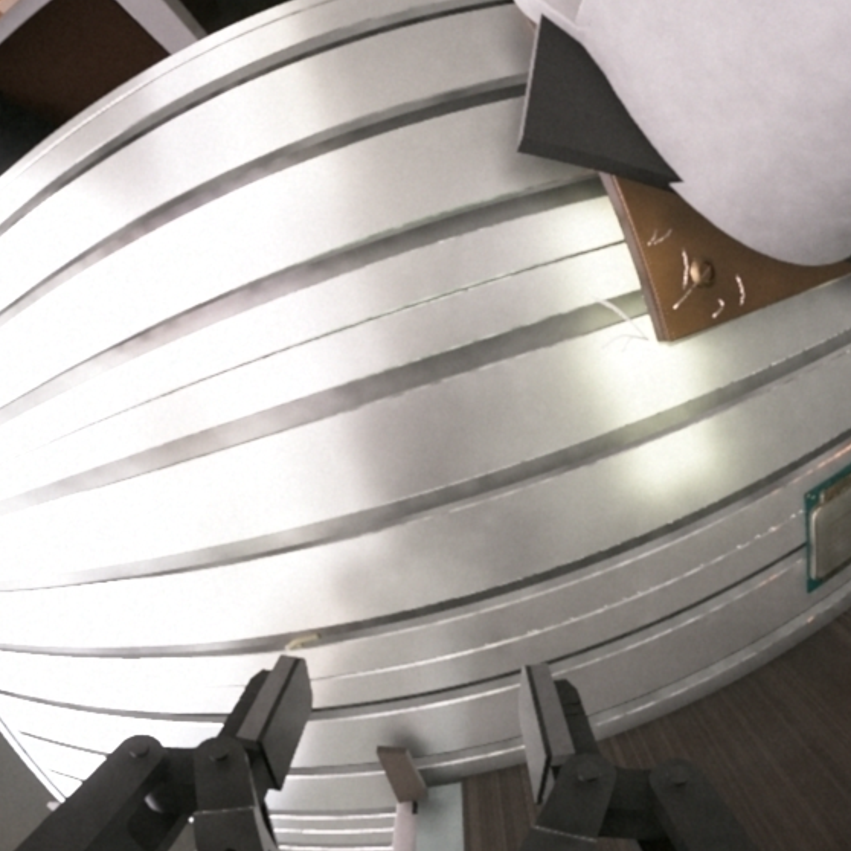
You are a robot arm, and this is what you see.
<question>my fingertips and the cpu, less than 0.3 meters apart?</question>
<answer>yes</answer>
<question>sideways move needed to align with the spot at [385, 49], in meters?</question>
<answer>0.011 meters left</answer>
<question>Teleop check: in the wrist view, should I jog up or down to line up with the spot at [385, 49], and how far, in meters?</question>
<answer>0.197 meters up</answer>
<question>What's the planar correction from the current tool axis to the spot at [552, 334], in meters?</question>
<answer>0.044 meters right / 0.100 meters up</answer>
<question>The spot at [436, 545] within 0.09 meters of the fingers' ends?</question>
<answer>yes</answer>
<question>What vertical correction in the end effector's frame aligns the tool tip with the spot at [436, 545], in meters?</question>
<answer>0.033 meters up</answer>
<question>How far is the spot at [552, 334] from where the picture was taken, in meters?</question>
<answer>0.151 meters</answer>
